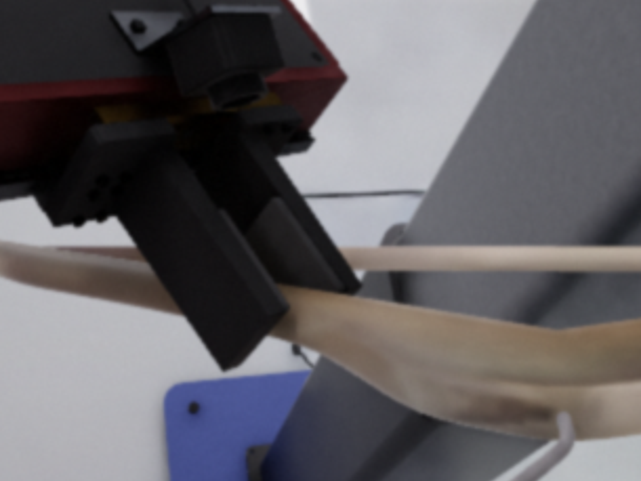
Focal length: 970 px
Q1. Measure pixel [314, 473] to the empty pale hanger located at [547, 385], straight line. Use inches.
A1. ~35.0 inches

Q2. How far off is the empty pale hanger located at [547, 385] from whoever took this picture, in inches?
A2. The depth is 7.9 inches.

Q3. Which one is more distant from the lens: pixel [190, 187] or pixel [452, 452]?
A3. Pixel [452, 452] is further away.

